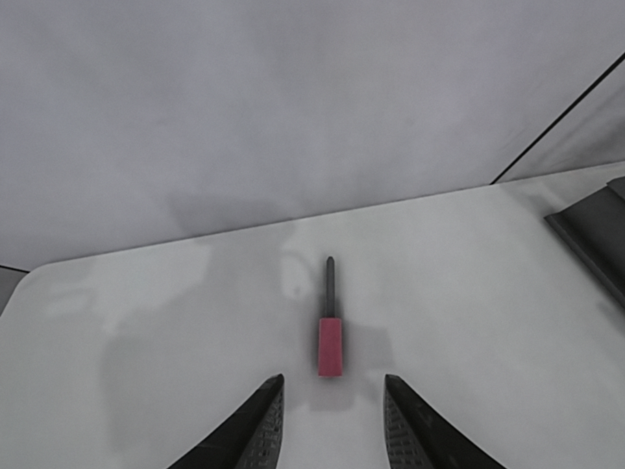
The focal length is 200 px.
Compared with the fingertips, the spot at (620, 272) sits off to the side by 20 centimetres to the right.
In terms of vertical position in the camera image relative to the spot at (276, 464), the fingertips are further up.
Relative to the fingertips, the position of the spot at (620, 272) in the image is higher.
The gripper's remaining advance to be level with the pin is 4 centimetres.
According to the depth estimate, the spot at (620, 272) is 14 centimetres from the camera.
